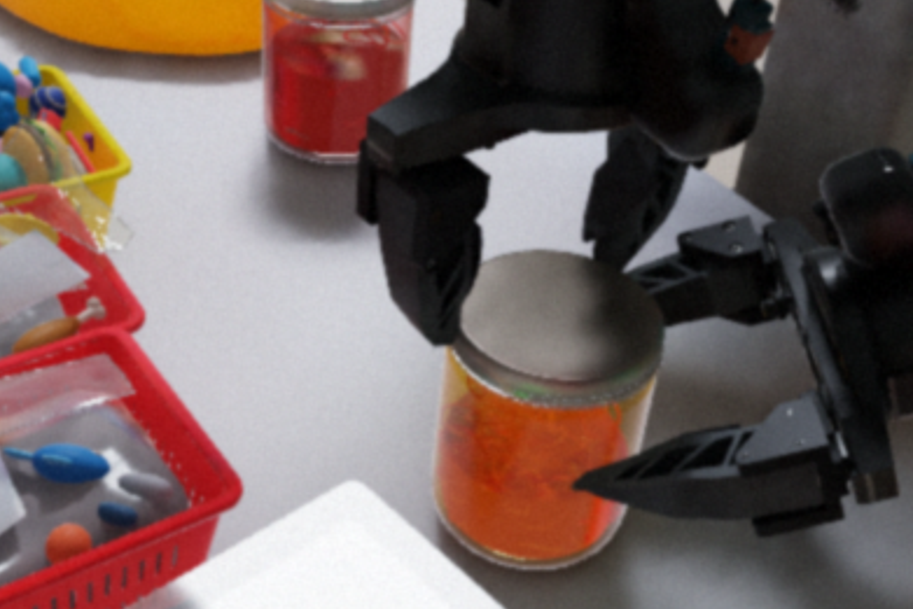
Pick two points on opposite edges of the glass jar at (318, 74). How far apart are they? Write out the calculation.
True size ≈ 8.1 cm
Endpoints: (262, 70), (408, 82)
Size in pixels = √((408 - 262)² + (82 - 70)²) = 146 px
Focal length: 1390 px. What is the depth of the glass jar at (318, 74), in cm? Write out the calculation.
Distance = focal length × true size / size in pixels = 1390 × 8.1 / 146 = 77.1 cm
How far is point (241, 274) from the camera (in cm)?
69.4
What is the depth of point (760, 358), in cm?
67.5
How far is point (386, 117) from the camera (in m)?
0.44
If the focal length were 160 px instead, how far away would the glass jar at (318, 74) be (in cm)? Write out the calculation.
Distance = focal length × true size / size in pixels = 160 × 8.1 / 146 = 8.9 cm
